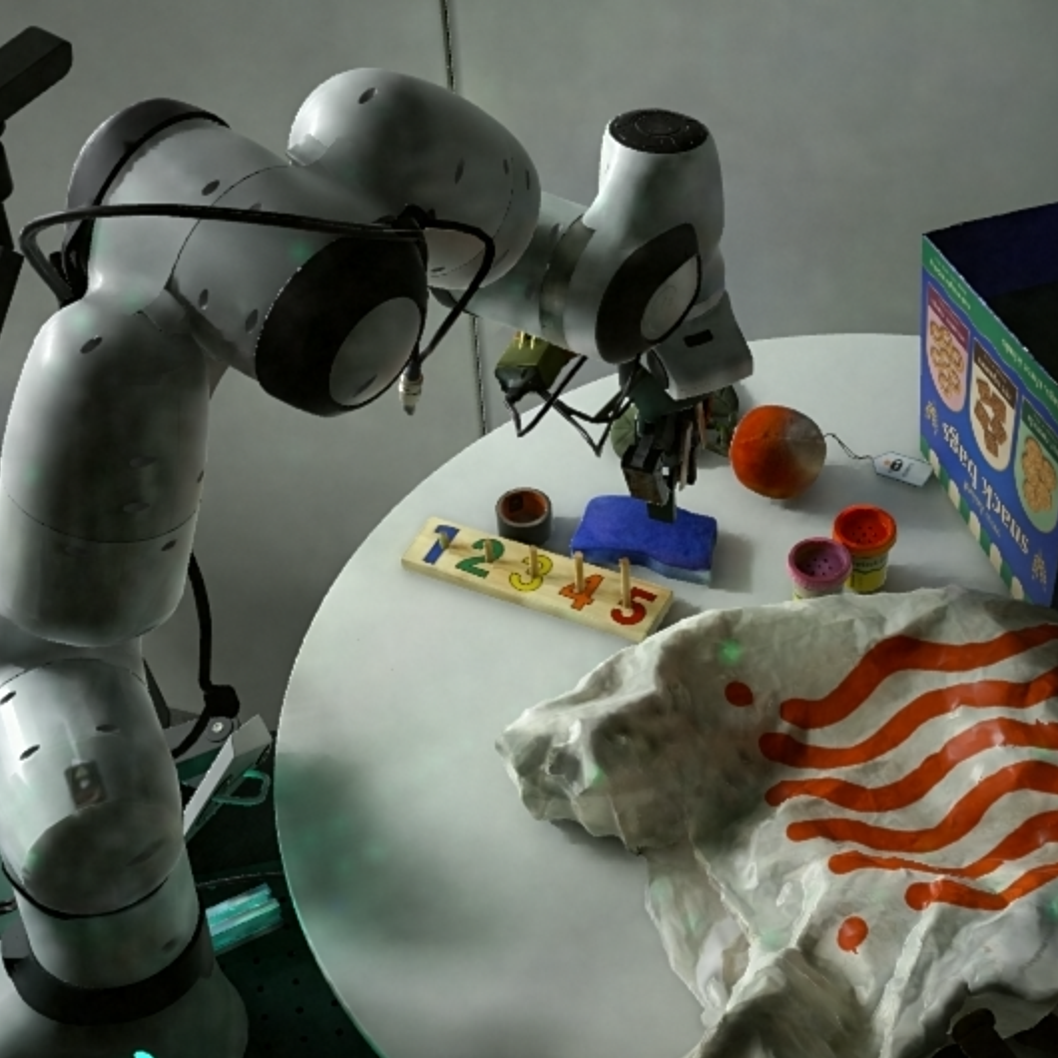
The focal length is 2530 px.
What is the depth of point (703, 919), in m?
1.793
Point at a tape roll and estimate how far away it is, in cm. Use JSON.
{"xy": [520, 531], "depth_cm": 204.4}
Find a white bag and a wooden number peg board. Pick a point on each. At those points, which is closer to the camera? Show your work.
White bag: pixel (843, 785), depth ≈ 181.4 cm
Wooden number peg board: pixel (615, 601), depth ≈ 199.7 cm
Depths: 181.4 < 199.7
Closer: white bag
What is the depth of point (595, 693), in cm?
182.4
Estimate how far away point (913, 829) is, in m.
1.791
